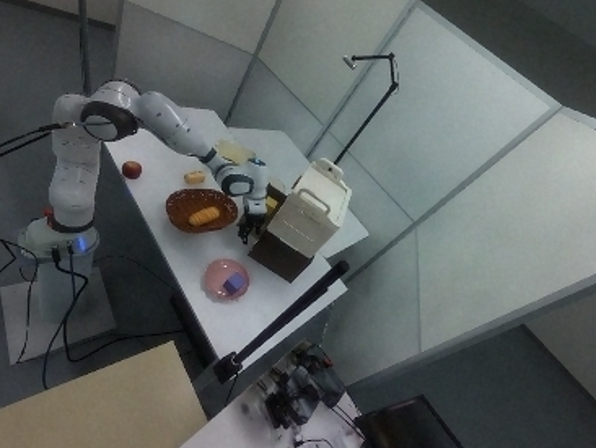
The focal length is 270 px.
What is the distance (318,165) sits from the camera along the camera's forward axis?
1.339m

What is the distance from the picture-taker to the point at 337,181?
1.356m

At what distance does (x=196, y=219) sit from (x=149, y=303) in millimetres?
812

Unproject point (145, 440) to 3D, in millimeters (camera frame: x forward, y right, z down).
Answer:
(854, -443, 630)

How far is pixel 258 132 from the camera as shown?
2.175m

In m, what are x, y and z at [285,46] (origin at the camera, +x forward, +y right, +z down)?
(2.177, -0.095, -1.462)

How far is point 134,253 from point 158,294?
0.331 meters

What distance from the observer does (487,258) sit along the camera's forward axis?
1115 millimetres

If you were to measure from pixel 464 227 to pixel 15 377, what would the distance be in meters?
2.212

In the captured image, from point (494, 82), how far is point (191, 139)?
160.7 cm

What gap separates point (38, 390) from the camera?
1.310 meters

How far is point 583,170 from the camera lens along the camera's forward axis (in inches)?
37.67

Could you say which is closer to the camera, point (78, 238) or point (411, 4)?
point (78, 238)

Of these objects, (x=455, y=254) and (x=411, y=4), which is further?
(x=411, y=4)

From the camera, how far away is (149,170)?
139.2 centimetres

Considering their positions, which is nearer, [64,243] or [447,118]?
[64,243]

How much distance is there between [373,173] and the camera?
200.1 centimetres
